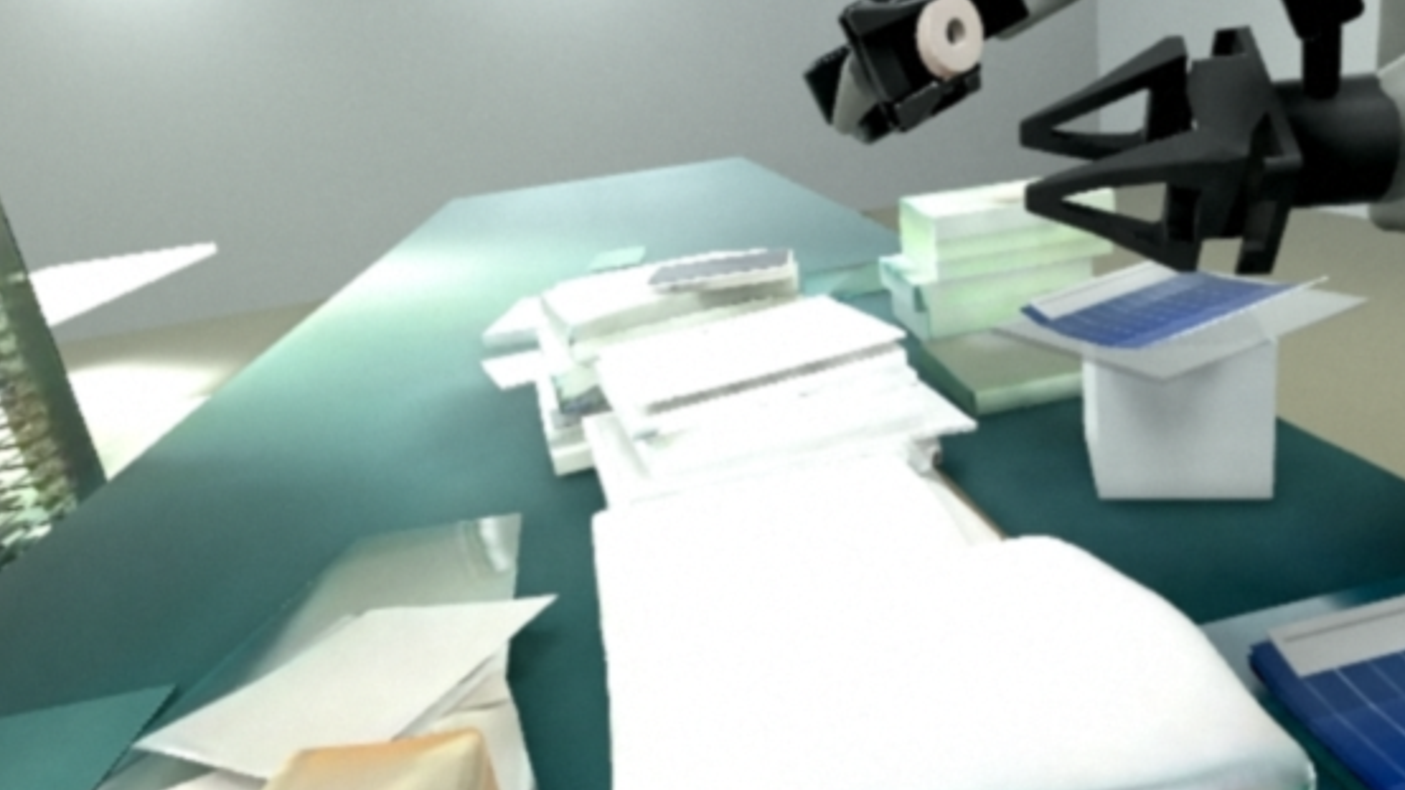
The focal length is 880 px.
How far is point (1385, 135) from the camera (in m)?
0.355
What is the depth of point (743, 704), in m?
0.345
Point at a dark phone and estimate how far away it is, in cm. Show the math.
Position in the image: (710, 275)
Opposite edges: (645, 283), (792, 262)
Span in the image = √((792 - 645)² + (283 - 262)²) = 148 px
Actual span ≈ 15.3 cm
Depth = focal length × actual span / span in the image = 880 × 15.3 / 148 = 91.0 cm
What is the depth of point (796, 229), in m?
1.994
